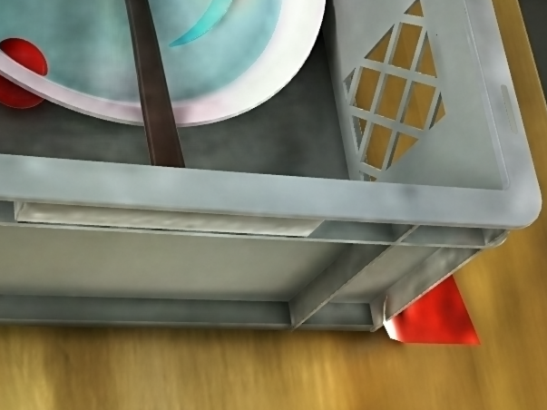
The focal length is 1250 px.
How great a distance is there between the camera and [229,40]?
1.951ft

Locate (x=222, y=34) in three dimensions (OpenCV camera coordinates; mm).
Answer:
(-24, -81, 594)

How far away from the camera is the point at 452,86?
519 mm

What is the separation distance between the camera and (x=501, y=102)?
497mm

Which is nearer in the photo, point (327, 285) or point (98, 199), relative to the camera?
point (98, 199)

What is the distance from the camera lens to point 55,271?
48.1 cm

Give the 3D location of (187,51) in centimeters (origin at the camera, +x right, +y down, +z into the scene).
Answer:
(-4.0, -7.1, 57.9)

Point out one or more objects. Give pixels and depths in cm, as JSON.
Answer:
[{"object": "dark brown utensil", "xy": [159, 121], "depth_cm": 52.7}]

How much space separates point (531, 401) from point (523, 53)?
0.206 m

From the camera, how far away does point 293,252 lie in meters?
0.497

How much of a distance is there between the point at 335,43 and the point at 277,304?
0.143 metres

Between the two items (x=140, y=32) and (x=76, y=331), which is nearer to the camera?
(x=76, y=331)

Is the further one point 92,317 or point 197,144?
point 197,144

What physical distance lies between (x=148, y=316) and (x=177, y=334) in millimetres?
18

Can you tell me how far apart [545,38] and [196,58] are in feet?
4.499

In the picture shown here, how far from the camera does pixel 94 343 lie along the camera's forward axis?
1.673ft

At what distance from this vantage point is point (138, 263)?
48.5 centimetres

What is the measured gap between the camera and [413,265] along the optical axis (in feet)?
1.737
